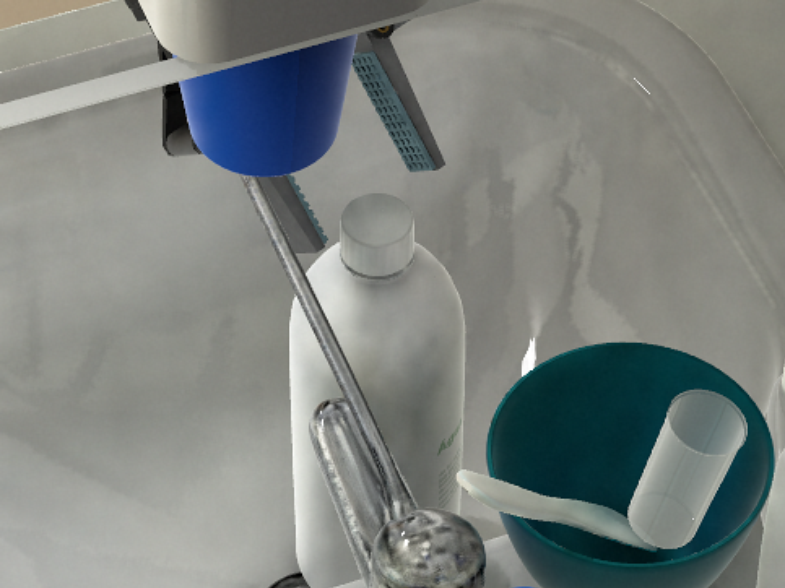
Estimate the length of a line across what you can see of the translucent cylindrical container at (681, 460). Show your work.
True size ≈ 3.3 cm
Edges: (651, 452), (719, 486)
Size in the image = √((719 − 651)² + (486 − 452)²) = 76 px
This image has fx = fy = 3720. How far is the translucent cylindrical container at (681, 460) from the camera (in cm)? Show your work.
Distance = focal length × true size ÷ size in the image = 3720 × 3.3 ÷ 76 = 161.5 cm
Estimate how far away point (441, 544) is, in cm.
153.7
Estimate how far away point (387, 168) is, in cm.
190.3
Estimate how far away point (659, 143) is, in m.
1.85
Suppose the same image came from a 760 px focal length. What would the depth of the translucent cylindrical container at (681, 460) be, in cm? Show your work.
Distance = focal length × true size ÷ size in the image = 760 × 3.3 ÷ 76 = 33.0 cm
